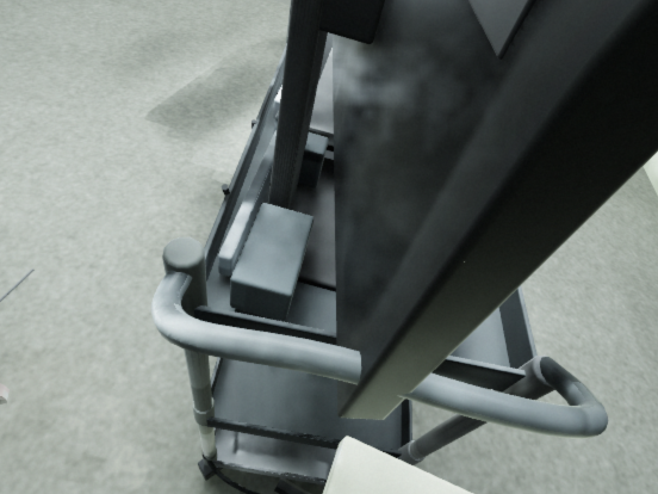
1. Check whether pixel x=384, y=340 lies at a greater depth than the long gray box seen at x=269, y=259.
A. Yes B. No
B. No
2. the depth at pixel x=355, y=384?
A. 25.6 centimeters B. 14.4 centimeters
A. 25.6 centimeters
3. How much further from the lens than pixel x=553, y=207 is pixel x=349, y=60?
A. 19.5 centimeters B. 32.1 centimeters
B. 32.1 centimeters
